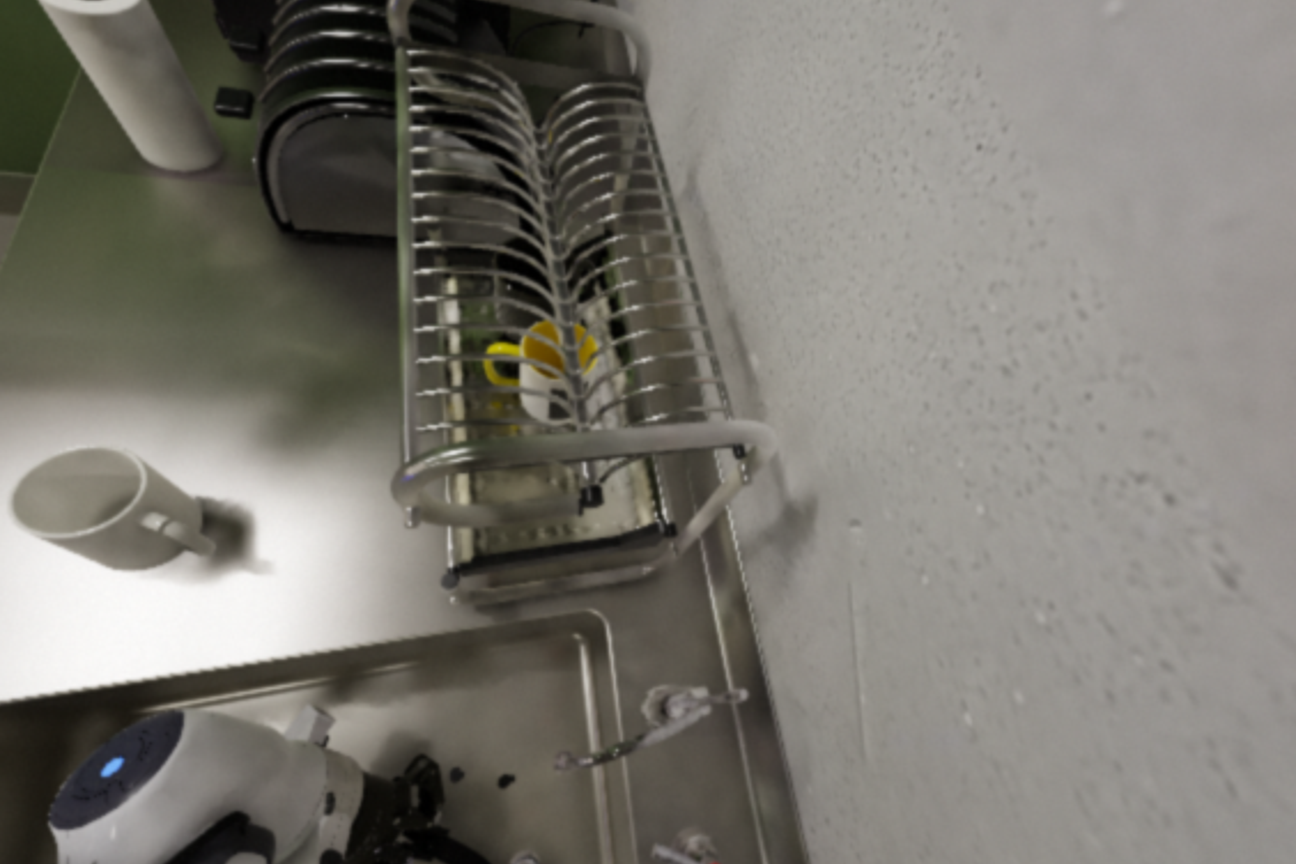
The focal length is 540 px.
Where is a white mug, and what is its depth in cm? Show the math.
Position in the image: (88, 504)
Opposite edges: (94, 562), (139, 457)
Span in the image = sqrt((139 - 94)^2 + (562 - 457)^2) = 114 px
Actual span: about 10.0 cm
Depth = focal length * actual span / span in the image = 540 * 10.0 / 114 = 47.4 cm
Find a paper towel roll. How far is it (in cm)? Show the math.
Position in the image: (127, 67)
Opposite edges: (94, 83), (165, 36)
Span in the image = sqrt((165 - 94)^2 + (83 - 36)^2) = 85 px
Actual span: about 9.5 cm
Depth = focal length * actual span / span in the image = 540 * 9.5 / 85 = 60.4 cm
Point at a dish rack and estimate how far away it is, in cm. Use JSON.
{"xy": [531, 506], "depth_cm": 38.3}
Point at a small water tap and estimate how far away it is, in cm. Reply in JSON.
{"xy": [658, 704], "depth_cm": 54.8}
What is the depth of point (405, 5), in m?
0.467
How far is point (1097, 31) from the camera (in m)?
0.231
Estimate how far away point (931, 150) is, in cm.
32.0
